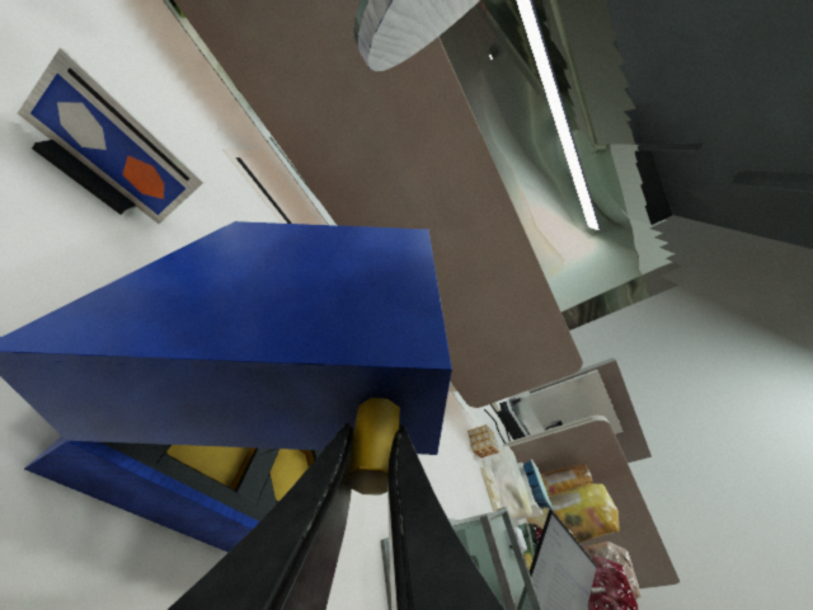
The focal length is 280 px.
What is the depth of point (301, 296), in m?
0.136
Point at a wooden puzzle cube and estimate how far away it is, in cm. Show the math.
Pixel: (483, 437)
Edge pixels: (478, 427), (487, 456)
Size in the image = √((487 − 478)² + (456 − 427)²) = 30 px
Real size ≈ 7.7 cm
Distance = focal length × real size ÷ size in the image = 280 × 7.7 ÷ 30 = 71.9 cm
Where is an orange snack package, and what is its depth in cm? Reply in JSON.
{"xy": [557, 486], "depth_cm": 83.0}
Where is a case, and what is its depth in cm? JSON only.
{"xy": [287, 318], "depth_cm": 12.0}
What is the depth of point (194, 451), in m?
0.174
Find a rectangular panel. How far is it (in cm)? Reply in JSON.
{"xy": [130, 170], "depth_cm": 22.7}
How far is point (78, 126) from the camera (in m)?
0.207
